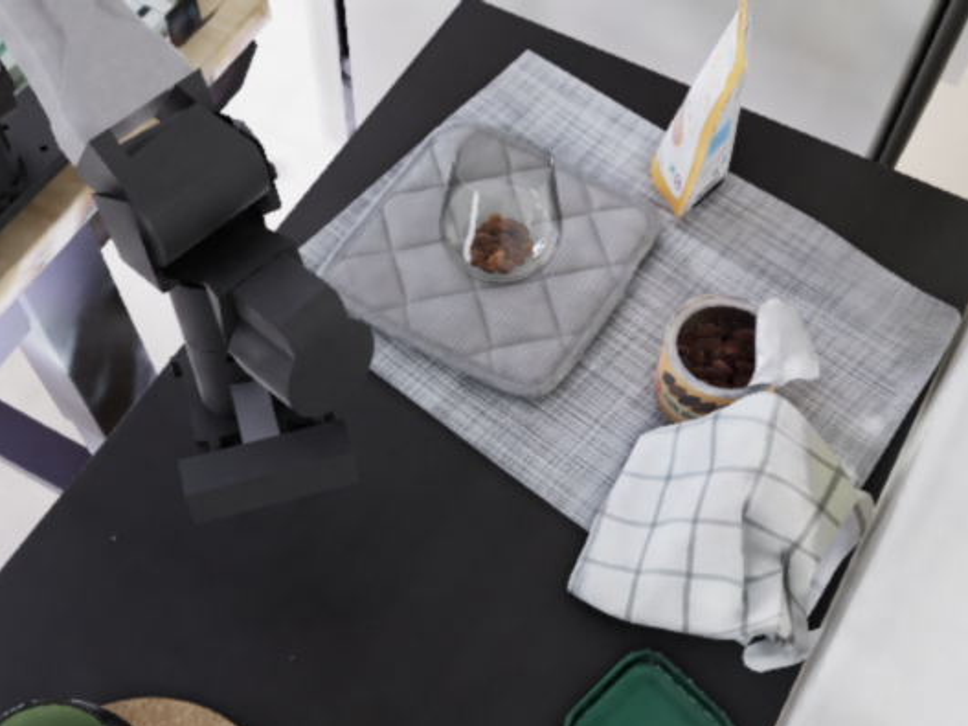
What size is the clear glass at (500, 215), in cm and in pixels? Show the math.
True size ≈ 11.3 cm
Endpoints: (500, 123), (500, 282)
Size in pixels = 282 - 123 = 159 px
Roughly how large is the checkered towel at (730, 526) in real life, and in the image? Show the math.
True size ≈ 16.6 cm
Endpoints: (683, 632), (786, 400)
Size in pixels = √((786 - 683)² + (632 - 400)²) = 254 px
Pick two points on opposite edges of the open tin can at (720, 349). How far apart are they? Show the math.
True size ≈ 10.5 cm
Endpoints: (655, 372), (800, 322)
Size in pixels = √((800 - 655)² + (372 - 322)²) = 153 px
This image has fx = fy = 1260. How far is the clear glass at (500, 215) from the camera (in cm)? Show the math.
Depth = focal length · true size / size in pixels = 1260 · 11.3 / 159 = 89.5 cm
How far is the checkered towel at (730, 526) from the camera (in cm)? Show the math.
Depth = focal length · true size / size in pixels = 1260 · 16.6 / 254 = 82.3 cm
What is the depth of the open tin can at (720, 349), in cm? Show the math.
Depth = focal length · true size / size in pixels = 1260 · 10.5 / 153 = 86.5 cm
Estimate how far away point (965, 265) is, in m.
0.983
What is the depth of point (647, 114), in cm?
105.5
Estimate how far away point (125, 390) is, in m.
1.255
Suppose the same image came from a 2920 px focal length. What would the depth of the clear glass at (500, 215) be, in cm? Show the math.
Depth = focal length · true size / size in pixels = 2920 · 11.3 / 159 = 207.5 cm
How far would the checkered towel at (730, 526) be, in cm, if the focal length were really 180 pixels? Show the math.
Depth = focal length · true size / size in pixels = 180 · 16.6 / 254 = 11.8 cm
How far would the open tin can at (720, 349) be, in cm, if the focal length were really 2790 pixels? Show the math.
Depth = focal length · true size / size in pixels = 2790 · 10.5 / 153 = 191.5 cm
